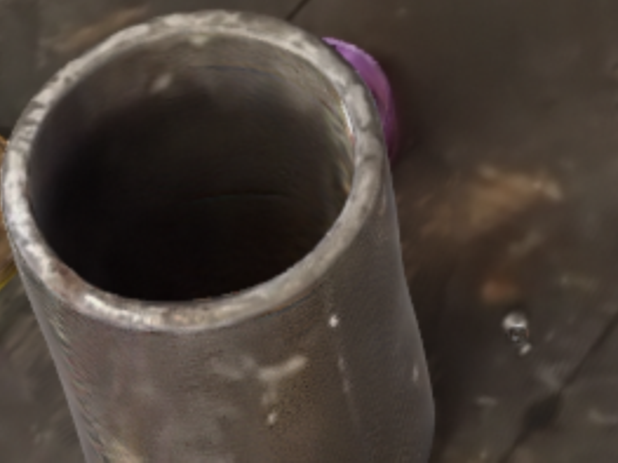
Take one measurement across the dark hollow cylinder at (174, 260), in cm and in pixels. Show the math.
Actual size: about 10.7 cm
Edge pixels: (26, 288), (396, 219)
Apparent size = sqrt((396 - 26)^2 + (288 - 219)^2) = 376 px
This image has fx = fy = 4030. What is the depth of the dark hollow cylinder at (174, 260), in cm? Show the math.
Distance from the camera = focal length * actual size / apparent size = 4030 * 10.7 / 376 = 114.7 cm
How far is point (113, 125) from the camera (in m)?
1.208
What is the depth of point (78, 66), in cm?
118.2
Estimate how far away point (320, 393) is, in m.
1.179
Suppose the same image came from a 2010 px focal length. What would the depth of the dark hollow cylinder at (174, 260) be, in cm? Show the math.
Distance from the camera = focal length * actual size / apparent size = 2010 * 10.7 / 376 = 57.2 cm
